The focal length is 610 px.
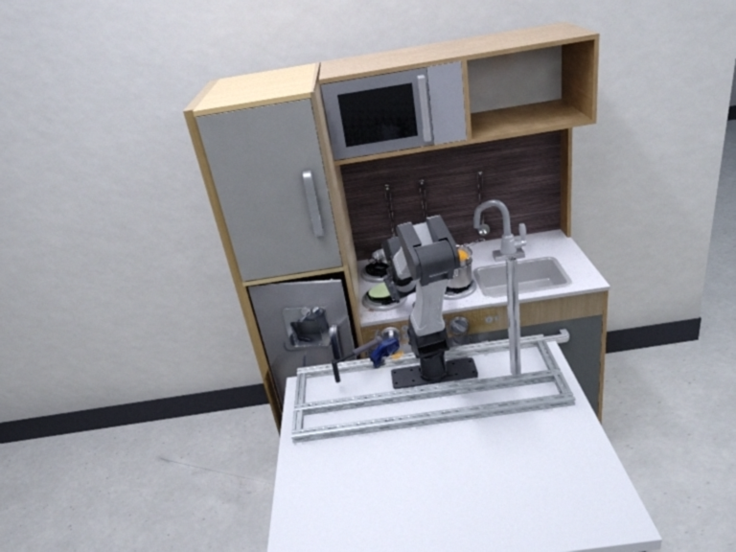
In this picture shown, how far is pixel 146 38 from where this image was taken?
1697 millimetres

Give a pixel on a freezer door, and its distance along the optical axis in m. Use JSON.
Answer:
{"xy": [278, 178], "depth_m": 1.433}

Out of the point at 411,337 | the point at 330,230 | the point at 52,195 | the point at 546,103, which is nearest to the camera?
the point at 411,337

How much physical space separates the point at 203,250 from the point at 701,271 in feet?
5.711

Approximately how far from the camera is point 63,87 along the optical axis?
5.740 feet

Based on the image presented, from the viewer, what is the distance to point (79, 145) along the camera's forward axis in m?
1.831

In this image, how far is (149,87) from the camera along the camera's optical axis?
1.761 m

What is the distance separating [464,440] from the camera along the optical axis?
123.0 centimetres

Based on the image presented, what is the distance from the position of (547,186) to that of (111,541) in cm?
173.8

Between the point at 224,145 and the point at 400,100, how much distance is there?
43.7 centimetres

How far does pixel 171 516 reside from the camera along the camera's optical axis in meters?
1.933

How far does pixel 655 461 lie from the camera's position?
1839 mm

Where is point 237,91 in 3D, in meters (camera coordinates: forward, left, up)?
(1.471, 0.317, 0.447)

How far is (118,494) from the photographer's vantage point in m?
2.050

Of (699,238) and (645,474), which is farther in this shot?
(699,238)

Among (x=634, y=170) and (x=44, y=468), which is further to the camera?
(x=44, y=468)

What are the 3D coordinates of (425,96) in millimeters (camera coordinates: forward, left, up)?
(1460, -137, 432)

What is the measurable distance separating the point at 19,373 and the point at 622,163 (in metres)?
2.229
